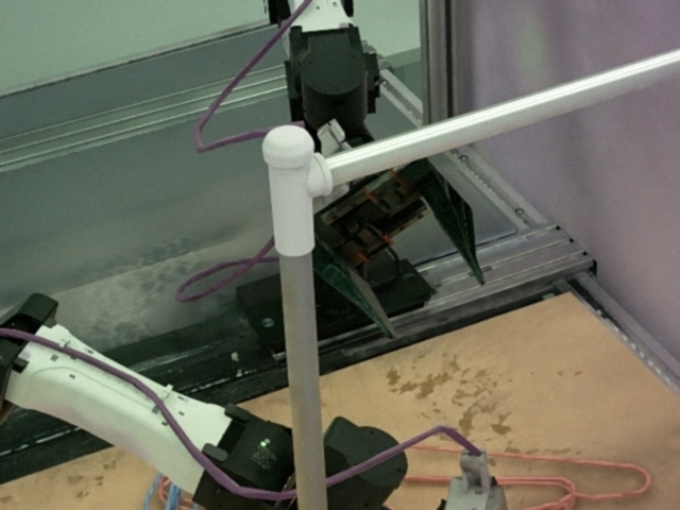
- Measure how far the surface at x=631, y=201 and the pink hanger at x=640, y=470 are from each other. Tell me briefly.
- About 32cm apart.
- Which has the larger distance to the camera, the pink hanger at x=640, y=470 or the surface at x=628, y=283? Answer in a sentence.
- I think the surface at x=628, y=283.
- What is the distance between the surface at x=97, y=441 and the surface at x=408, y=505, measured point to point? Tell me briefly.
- About 33cm.
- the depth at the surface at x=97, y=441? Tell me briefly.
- Estimated at 161cm.
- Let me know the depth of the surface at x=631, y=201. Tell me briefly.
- Roughly 170cm.
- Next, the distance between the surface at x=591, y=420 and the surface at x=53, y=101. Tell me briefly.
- Straight line: 96cm.
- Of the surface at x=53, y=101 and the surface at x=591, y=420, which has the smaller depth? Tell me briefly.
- The surface at x=591, y=420, I think.
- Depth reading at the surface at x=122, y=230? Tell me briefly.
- 192cm from the camera.
